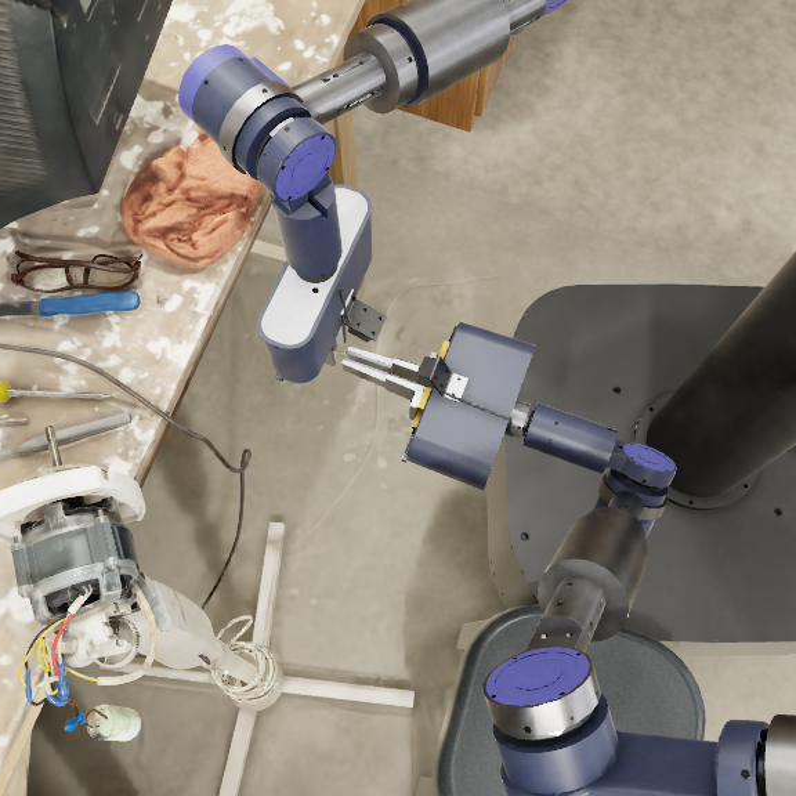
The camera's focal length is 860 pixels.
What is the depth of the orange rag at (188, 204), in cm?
95.4
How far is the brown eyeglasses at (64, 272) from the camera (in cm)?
97.9
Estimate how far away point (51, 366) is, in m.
0.94
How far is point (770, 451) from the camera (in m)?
1.08
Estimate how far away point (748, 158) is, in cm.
202.5
